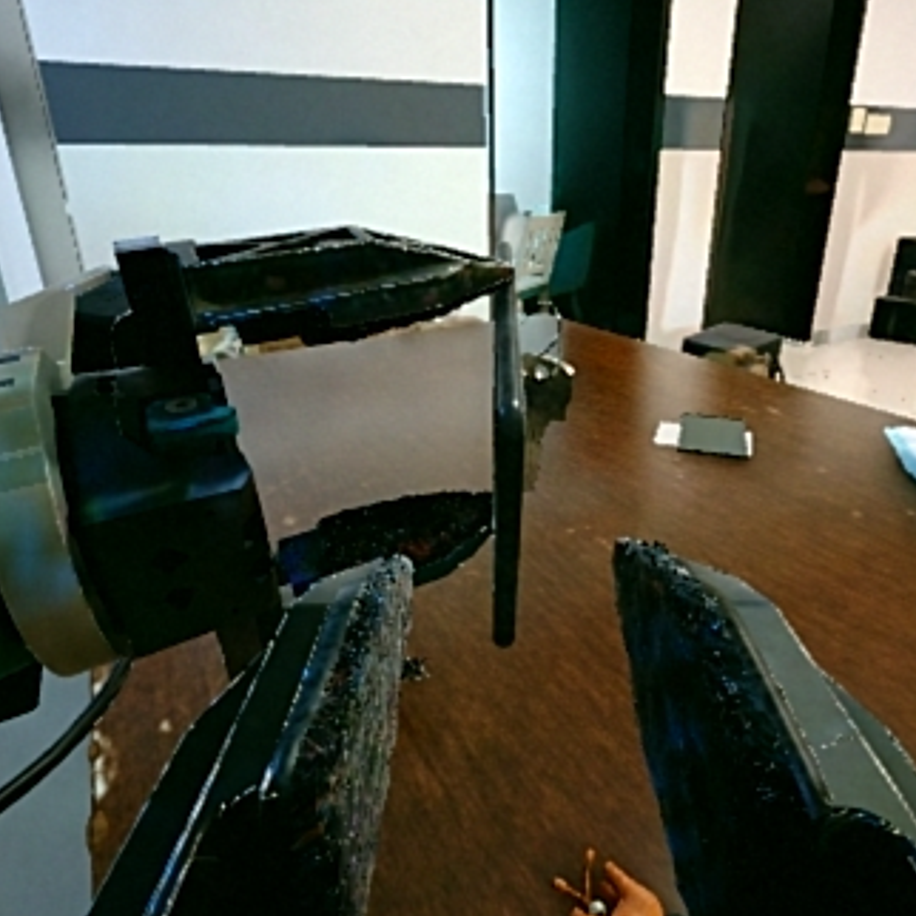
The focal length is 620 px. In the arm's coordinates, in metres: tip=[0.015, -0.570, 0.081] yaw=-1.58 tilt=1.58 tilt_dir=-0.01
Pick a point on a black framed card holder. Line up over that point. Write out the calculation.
Black framed card holder: pixel (519, 445)
Spot straight below the gripper: below the picture
Gap right in the picture ~ 0.002 m
Gap up in the picture ~ 0.015 m
Picture right, in the arm's axes = (cos(yaw), sin(yaw)) = (cos(-1.58), sin(-1.58)) = (-0.009, -1.000)
Picture up, in the arm's axes = (-sin(yaw), cos(yaw)) = (1.000, -0.009)
Move = gap right * picture right + gap up * picture up = 0.002 * (-0.009, -1.000) + 0.015 * (1.000, -0.009) = (0.015, -0.002) m
Goal = tip + move = (0.015, -0.570) + (0.015, -0.002) = (0.030, -0.572) m
Distance to move = sqrt(0.015**2 + (-0.002)**2) = 0.015 m
Lined up before the move (within 0.02 m)? 0.015 < 0.02, so yes
